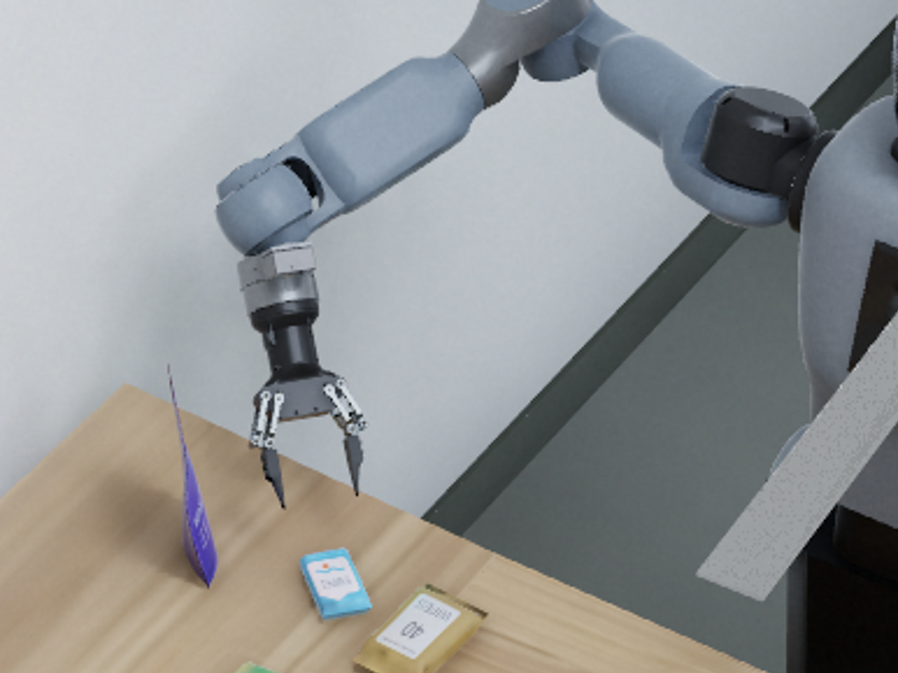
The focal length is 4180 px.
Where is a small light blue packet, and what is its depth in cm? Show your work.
Pixel: (326, 571)
Edge pixels: (312, 594), (358, 574)
Apparent size = √((358 - 312)² + (594 - 574)²) = 50 px
True size ≈ 5.2 cm
Depth = focal length · true size / apparent size = 4180 · 5.2 / 50 = 434.7 cm
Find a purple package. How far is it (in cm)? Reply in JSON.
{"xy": [196, 520], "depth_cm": 410.3}
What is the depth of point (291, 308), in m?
4.124
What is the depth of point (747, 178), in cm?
395.1
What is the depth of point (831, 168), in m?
3.868
